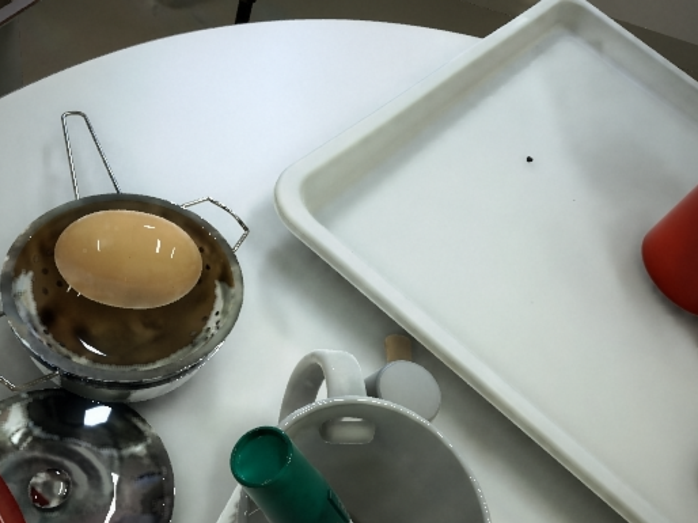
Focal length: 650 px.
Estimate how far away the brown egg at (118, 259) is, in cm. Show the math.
Real size ≈ 6.2 cm
Edge pixels: (54, 259), (200, 259)
Size in the image = 200 - 54 = 146 px
Distance from the camera = focal length · real size / size in the image = 650 · 6.2 / 146 = 27.6 cm
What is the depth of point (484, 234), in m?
0.428
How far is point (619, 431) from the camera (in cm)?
37.1
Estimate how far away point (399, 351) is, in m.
0.351
